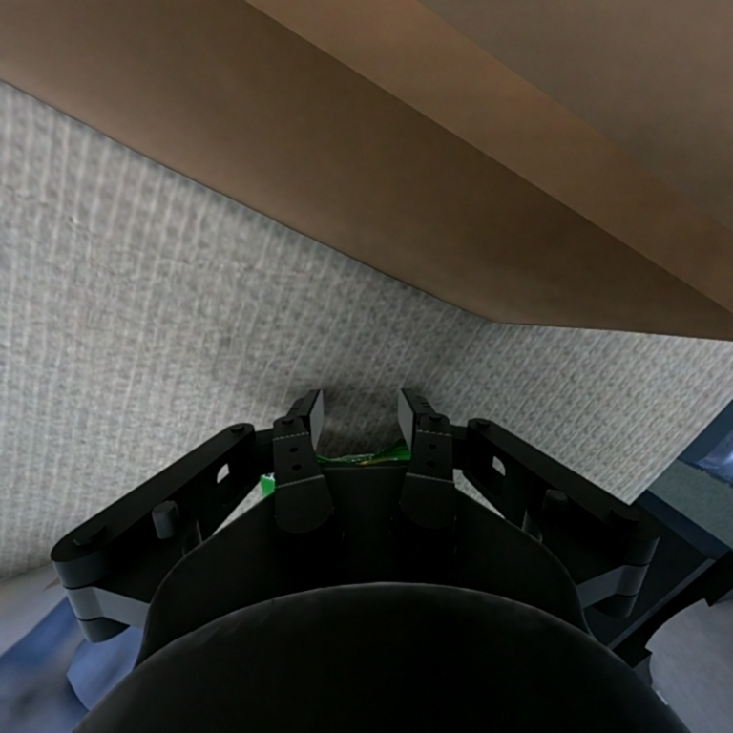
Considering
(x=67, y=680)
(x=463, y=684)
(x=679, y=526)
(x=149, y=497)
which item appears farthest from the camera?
(x=679, y=526)

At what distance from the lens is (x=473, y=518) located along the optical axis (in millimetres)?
63

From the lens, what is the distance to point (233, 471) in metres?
0.101

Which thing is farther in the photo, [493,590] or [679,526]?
[679,526]

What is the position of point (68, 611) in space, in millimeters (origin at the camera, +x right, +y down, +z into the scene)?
(-169, 139, 146)

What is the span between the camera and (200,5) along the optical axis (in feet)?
0.096

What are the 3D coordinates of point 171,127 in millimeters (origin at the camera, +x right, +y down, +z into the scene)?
(-54, -66, 71)

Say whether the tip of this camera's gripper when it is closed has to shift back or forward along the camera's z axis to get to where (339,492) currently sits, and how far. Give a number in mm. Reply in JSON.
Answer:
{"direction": "back", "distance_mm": 81}

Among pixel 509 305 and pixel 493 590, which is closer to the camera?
pixel 493 590

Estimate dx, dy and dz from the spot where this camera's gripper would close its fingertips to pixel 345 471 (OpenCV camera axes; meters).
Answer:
(-0.003, 0.009, -0.072)

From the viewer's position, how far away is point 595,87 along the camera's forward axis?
0.100 feet

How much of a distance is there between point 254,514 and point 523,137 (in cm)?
8.6

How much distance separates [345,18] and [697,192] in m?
0.049

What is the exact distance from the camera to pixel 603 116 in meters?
0.031

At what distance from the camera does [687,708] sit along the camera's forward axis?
22.6 centimetres

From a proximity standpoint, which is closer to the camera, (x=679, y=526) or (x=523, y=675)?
(x=523, y=675)

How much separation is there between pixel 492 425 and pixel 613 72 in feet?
0.320

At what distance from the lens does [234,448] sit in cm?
9.2

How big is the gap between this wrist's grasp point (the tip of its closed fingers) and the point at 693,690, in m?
0.382

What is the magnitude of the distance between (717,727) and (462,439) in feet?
1.217

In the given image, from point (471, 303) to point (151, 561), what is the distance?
0.473 feet

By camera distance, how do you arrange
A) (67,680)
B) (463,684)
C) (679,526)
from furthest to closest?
(679,526)
(67,680)
(463,684)

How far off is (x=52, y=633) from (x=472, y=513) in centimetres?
23.3

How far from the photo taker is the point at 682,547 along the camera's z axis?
246 mm

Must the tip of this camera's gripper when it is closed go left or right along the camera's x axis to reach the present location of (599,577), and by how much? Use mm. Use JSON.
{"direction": "right", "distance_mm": 54}

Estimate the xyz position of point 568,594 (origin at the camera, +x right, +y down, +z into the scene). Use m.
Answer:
(0.037, 0.042, 0.047)

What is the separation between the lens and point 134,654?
162mm
